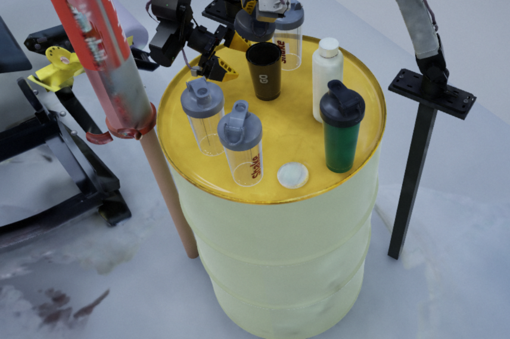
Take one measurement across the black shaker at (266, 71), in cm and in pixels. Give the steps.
Physical span: about 7.7 cm
Edges: (249, 71), (281, 71)
Apparent span = 281 - 249 = 32 px
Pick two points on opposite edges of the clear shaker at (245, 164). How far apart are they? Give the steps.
Physical span: about 7.2 cm
Edges: (230, 167), (262, 161)
Apparent span = sqrt((262 - 230)^2 + (167 - 161)^2) = 33 px
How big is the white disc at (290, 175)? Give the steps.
Physical span: about 7.2 cm
Edges: (277, 175), (308, 175)
Apparent span = 308 - 277 = 31 px
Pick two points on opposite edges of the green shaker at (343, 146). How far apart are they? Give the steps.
Physical span: about 7.1 cm
Edges: (324, 145), (356, 148)
Apparent span = sqrt((356 - 324)^2 + (148 - 145)^2) = 32 px
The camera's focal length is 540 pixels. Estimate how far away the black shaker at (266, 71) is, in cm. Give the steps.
Depth = focal length * physical span / apparent span = 540 * 7.7 / 32 = 129.9 cm
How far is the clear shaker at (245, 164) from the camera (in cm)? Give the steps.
Depth = focal length * physical span / apparent span = 540 * 7.2 / 33 = 117.8 cm
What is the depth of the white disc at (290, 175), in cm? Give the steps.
Depth = focal length * physical span / apparent span = 540 * 7.2 / 31 = 125.4 cm
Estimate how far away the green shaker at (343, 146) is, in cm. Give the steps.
Depth = focal length * physical span / apparent span = 540 * 7.1 / 32 = 119.8 cm
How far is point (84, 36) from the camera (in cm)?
119.0
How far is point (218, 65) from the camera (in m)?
1.261
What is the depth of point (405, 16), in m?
1.175
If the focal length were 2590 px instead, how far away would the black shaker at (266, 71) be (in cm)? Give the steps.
Depth = focal length * physical span / apparent span = 2590 * 7.7 / 32 = 623.2 cm
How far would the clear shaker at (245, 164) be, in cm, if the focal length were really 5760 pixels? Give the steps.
Depth = focal length * physical span / apparent span = 5760 * 7.2 / 33 = 1256.7 cm
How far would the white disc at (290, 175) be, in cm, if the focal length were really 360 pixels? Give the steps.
Depth = focal length * physical span / apparent span = 360 * 7.2 / 31 = 83.6 cm
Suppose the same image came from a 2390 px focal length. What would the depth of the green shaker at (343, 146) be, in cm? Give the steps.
Depth = focal length * physical span / apparent span = 2390 * 7.1 / 32 = 530.3 cm
